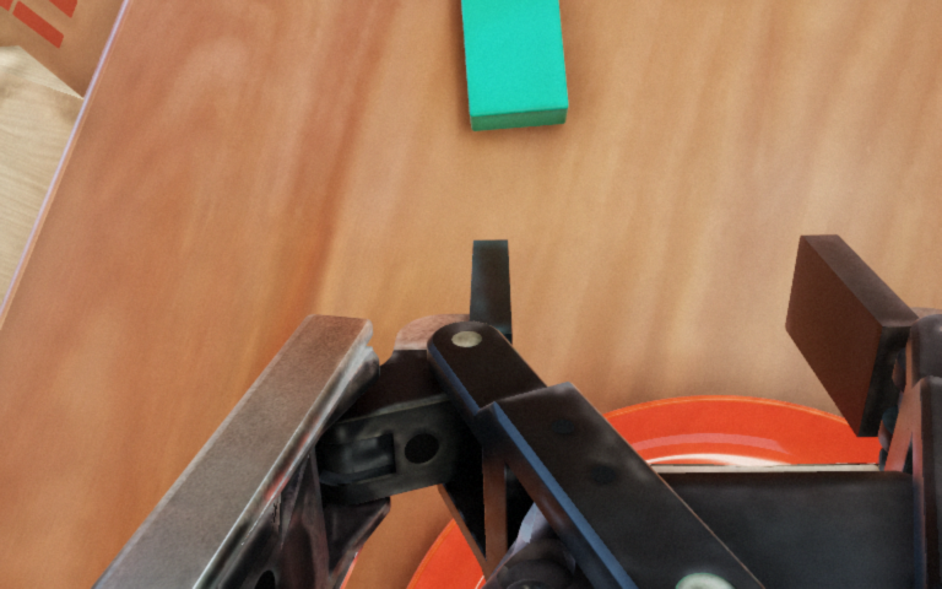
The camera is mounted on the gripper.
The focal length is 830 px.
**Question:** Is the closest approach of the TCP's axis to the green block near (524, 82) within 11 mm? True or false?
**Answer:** False

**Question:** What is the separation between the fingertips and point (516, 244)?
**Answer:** 86 mm

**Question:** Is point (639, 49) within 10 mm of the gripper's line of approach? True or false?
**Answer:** False

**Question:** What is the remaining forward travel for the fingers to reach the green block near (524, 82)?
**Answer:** 95 mm

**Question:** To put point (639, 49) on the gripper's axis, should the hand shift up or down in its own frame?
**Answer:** Up

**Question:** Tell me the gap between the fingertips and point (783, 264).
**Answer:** 97 mm

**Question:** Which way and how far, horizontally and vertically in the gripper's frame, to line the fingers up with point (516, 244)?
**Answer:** 23 mm left; 29 mm down

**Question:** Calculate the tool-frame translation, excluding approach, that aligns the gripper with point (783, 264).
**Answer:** 56 mm right; 32 mm down

